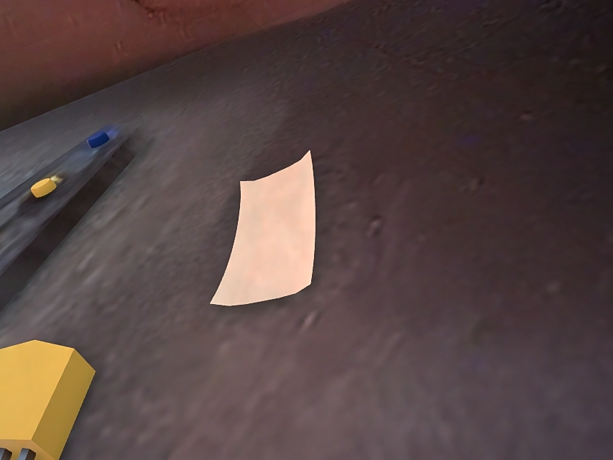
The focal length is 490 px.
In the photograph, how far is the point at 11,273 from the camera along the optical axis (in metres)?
0.28

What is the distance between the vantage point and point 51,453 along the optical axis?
0.18 metres

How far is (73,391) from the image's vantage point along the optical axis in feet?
0.66

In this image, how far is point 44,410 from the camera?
185 mm

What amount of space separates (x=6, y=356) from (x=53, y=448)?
0.05 meters

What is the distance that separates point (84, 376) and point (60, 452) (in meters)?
0.03

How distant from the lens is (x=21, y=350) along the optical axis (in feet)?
0.71

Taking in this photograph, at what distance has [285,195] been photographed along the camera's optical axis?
0.840 feet

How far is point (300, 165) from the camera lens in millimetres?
263

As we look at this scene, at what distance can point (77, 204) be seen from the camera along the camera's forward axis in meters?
0.32

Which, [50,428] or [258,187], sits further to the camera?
[258,187]

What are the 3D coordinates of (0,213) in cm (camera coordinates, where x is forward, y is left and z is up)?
(33.0, 20.4, 1.1)

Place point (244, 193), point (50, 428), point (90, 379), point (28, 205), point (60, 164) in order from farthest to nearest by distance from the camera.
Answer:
point (60, 164)
point (28, 205)
point (244, 193)
point (90, 379)
point (50, 428)

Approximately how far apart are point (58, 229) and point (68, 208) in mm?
15

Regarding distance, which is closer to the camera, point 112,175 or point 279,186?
point 279,186

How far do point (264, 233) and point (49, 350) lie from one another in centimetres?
10.6

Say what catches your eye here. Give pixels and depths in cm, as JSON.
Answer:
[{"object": "beige curved sheet", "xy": [266, 229], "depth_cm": 24.4}]

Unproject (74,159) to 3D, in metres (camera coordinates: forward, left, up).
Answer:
(0.360, 0.170, 0.052)
